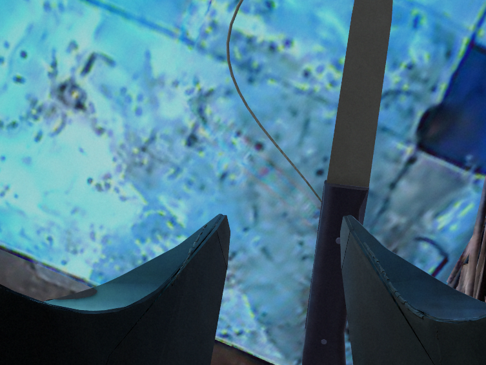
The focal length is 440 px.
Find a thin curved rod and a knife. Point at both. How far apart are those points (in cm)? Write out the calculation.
Thin curved rod: pixel (228, 39), depth ≈ 18.7 cm
Knife: pixel (367, 17), depth ≈ 17.4 cm
Gap in the image plane ≈ 5.7 cm
Depth gap = 18.7 - 17.4 = 1.3 cm
Total distance = √(gap in the image plane² + depth gap²) = √(5.7² + 1.3²) = 5.8 cm
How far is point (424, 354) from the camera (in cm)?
6.5
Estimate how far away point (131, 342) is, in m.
0.07
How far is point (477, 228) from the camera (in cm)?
19.7
